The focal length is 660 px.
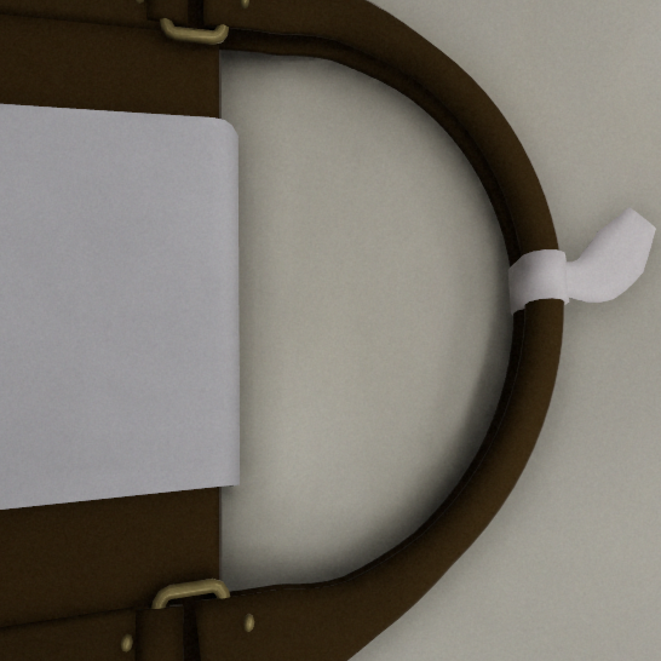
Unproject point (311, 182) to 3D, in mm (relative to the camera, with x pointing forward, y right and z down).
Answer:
(237, -6, -51)

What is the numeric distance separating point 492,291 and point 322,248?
0.061 meters

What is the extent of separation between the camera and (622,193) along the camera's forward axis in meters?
0.247

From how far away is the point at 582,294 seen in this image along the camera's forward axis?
215 mm

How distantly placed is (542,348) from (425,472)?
0.184ft

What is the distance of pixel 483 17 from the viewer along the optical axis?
259mm

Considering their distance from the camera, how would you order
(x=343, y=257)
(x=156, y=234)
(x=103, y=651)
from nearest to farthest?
(x=103, y=651) → (x=156, y=234) → (x=343, y=257)

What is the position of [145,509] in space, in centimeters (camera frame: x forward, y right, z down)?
(18.8, -5.1, 5.0)

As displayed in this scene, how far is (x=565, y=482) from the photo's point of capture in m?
0.219

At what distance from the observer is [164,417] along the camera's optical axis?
193 mm

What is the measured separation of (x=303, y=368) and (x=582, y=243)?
0.113m

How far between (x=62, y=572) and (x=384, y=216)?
14.9cm

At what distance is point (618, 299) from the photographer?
236mm

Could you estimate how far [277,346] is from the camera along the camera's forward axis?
0.222m

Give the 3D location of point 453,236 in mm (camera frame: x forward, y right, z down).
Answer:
(237, 44, -33)

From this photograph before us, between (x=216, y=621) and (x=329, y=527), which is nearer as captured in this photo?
(x=216, y=621)

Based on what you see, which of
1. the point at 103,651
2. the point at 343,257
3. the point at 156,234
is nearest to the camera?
the point at 103,651

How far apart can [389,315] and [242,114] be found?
86 mm

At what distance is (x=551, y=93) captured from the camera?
0.833 feet

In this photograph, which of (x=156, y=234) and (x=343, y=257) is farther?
(x=343, y=257)

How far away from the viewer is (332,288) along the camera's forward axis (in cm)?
22.9

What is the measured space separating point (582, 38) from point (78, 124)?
7.40 inches

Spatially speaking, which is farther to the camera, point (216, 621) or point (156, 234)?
point (156, 234)
